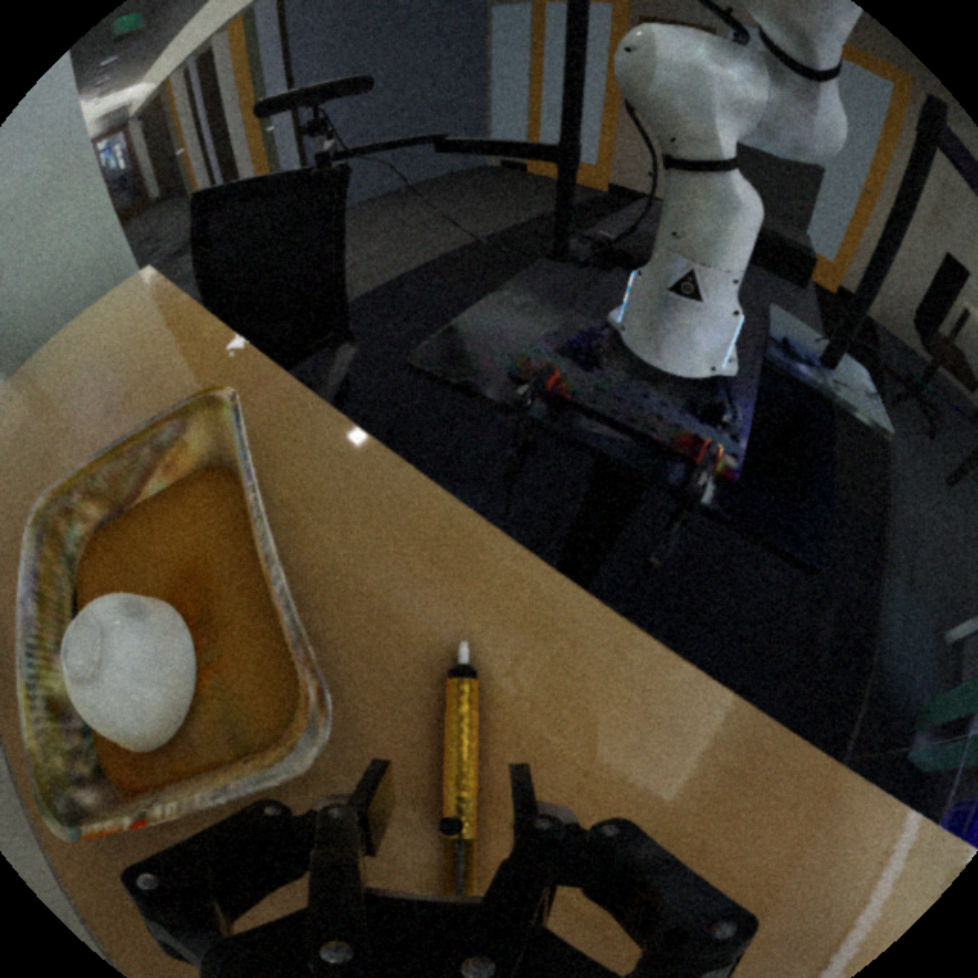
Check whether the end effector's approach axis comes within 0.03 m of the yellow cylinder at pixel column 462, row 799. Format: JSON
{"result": false}

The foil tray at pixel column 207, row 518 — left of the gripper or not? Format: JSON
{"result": true}

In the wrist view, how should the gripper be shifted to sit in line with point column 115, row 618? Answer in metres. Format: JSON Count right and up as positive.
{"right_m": -0.235, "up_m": 0.035}

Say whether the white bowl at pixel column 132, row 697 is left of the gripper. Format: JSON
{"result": true}

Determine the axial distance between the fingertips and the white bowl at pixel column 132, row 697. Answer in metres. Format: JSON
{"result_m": 0.040}

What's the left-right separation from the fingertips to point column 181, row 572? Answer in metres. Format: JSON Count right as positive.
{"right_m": -0.235}

